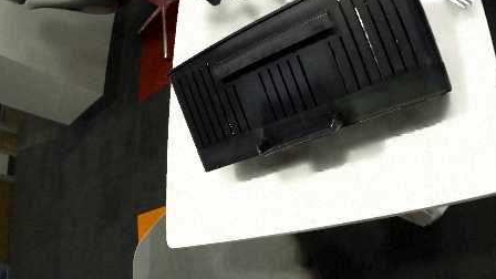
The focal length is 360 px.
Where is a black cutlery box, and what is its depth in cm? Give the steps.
Position in the image: (308, 47)
Edges: (282, 6), (319, 106)
Size in the image = √((319 - 282)² + (106 - 6)²) = 107 px
Real size ≈ 9.0 cm
Distance = focal length × real size / size in the image = 360 × 9.0 / 107 = 30.3 cm
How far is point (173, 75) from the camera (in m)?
0.357
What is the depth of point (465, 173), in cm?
27.4
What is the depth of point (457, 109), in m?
0.288
